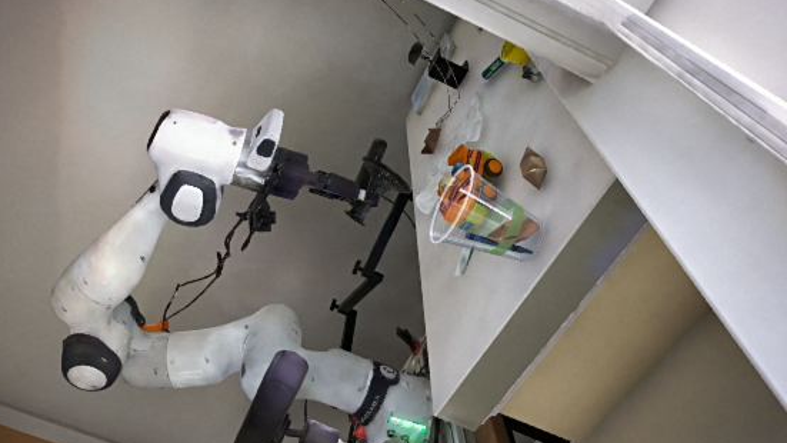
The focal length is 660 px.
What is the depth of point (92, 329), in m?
1.178
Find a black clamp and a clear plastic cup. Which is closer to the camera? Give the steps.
Black clamp: pixel (416, 53), depth ≈ 136.9 cm
Clear plastic cup: pixel (474, 213), depth ≈ 72.6 cm
Comparison: 72.6 < 136.9
Closer to the camera: clear plastic cup
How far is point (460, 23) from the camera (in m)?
1.621
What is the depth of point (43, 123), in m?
1.904
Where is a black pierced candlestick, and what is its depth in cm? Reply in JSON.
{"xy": [374, 180], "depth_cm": 104.4}
